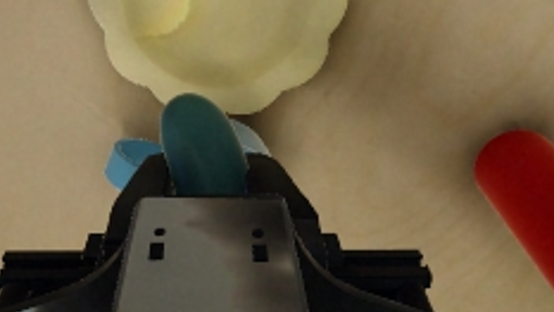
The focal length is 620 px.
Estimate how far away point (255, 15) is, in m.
0.239
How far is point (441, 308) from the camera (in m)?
0.293
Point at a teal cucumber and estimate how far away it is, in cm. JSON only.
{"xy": [203, 156], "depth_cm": 15.6}
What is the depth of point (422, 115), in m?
0.256
